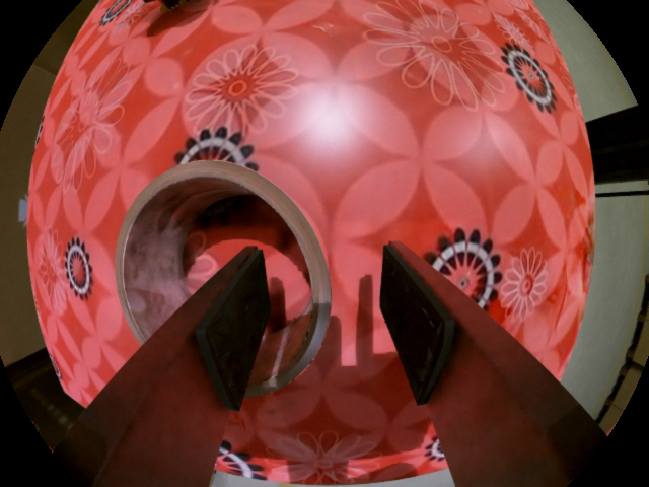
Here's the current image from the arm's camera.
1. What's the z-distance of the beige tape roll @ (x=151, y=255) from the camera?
~0.087 m
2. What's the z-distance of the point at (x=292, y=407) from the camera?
~0.124 m
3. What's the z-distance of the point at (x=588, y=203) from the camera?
~0.114 m
